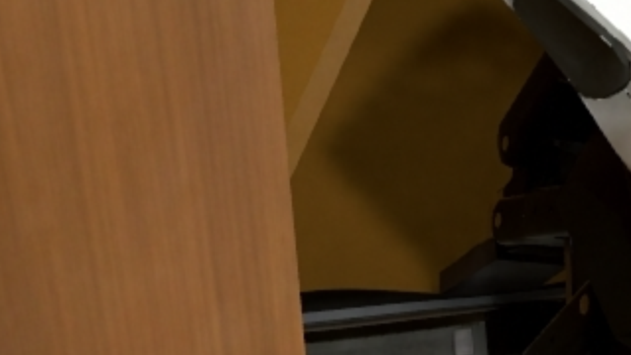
[INFO] greater camera distance (the surface at (257, 111), the surface at (527, 249)): the surface at (527, 249)
[INFO] est. distance the surface at (446, 304) to the surface at (257, 111): 0.44 m
[INFO] the surface at (446, 304) camera depth: 1.18 m
[INFO] Euclidean distance the surface at (527, 249) to the surface at (582, 288): 0.07 m
[INFO] the surface at (582, 288) depth estimate: 1.09 m
